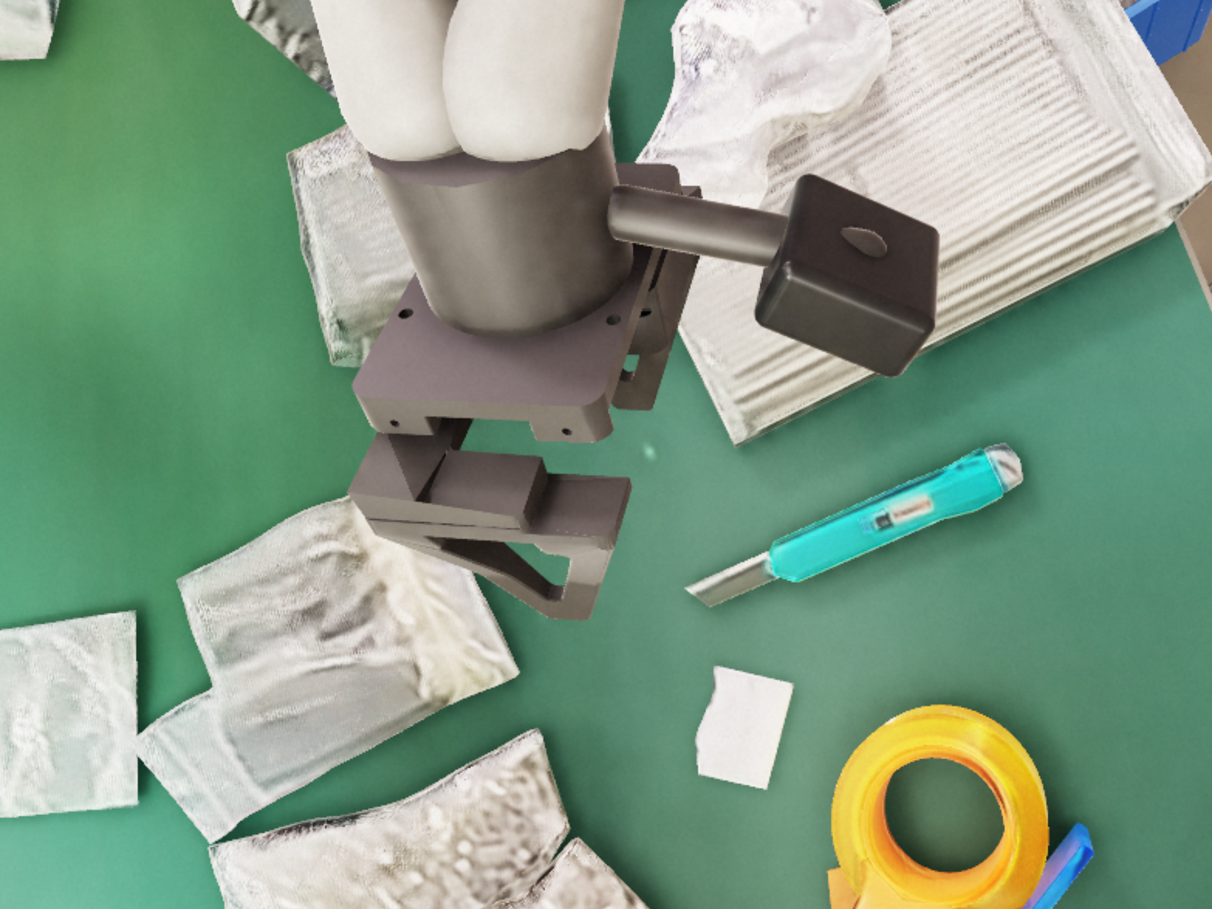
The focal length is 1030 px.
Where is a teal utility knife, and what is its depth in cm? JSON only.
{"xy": [836, 544], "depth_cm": 57.0}
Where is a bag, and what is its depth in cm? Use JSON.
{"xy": [768, 54], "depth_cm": 54.8}
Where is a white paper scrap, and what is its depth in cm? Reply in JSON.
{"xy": [760, 710], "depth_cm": 57.9}
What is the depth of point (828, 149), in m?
0.59
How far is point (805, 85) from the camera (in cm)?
54.6
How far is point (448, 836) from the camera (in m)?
0.58
